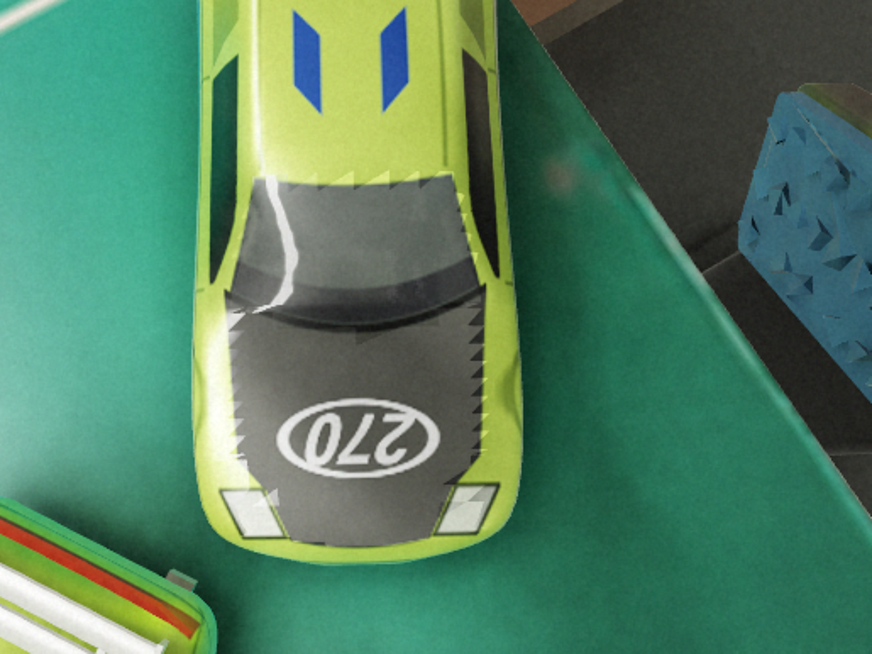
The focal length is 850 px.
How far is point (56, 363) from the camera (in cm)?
16.2
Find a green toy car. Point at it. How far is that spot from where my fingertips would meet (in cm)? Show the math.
Where the fingertips would meet: at (338, 177), depth ≈ 9.3 cm
Green toy car: at (346, 229), depth ≈ 13.0 cm
Forward = object depth - fingertip depth = 13.0 - 9.3 = 3.7 cm
Right of the fingertips ≈ 0.2 cm
Down from the fingertips ≈ 0.2 cm
Straight-line distance = √(forward² + right² + down²) = √(3.7² + 0.2² + 0.2²) = 3.7 cm
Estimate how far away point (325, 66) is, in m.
0.128
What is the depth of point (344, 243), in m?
0.130
